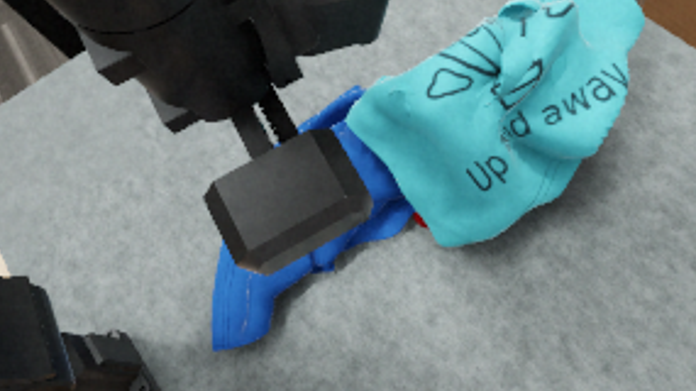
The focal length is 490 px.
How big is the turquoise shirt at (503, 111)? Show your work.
Physical size: about 24.3 cm
Edges: (400, 186), (641, 13)
Size in pixels = sqrt((641 - 400)^2 + (186 - 13)^2) = 297 px
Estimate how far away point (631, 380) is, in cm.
34.7
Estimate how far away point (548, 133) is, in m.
0.353
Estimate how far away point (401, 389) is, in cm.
36.2
